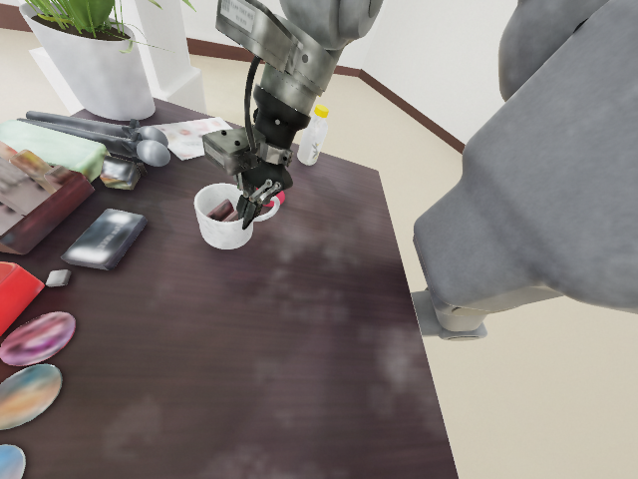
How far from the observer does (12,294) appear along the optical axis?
232mm

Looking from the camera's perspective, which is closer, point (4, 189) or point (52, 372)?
point (52, 372)

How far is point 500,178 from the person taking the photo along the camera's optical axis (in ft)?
0.856

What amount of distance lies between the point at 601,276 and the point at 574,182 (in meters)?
0.097

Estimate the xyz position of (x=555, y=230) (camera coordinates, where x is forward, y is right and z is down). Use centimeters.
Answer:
(20.0, 25.4, -1.0)

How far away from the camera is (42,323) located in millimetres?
247

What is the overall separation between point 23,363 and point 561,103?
0.706 metres

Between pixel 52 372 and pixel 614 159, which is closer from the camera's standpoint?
pixel 614 159

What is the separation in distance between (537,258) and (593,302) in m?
0.054

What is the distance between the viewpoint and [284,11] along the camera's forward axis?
0.176 metres

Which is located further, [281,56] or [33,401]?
[33,401]

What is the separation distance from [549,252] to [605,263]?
3.6 centimetres

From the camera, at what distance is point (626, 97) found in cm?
17.4

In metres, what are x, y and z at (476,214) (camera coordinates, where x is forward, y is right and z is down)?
(0.302, 0.253, -0.041)

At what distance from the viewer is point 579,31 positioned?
0.710 ft

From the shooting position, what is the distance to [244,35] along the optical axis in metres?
0.130

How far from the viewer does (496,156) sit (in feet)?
0.891
